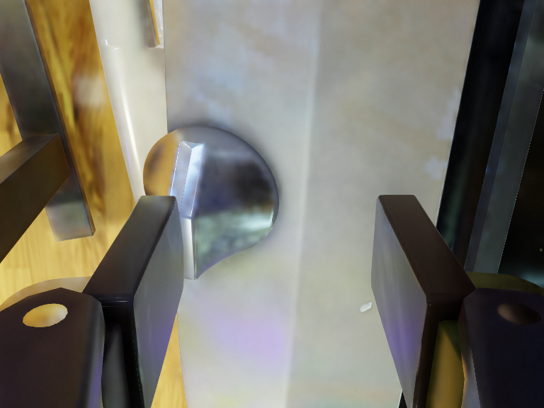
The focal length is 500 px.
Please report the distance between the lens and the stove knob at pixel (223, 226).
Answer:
16.7 centimetres.
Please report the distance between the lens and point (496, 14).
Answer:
18.8 centimetres.
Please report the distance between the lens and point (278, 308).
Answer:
19.3 centimetres.
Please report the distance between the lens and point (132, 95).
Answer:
23.2 centimetres.
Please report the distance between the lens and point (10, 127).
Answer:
102.8 centimetres.
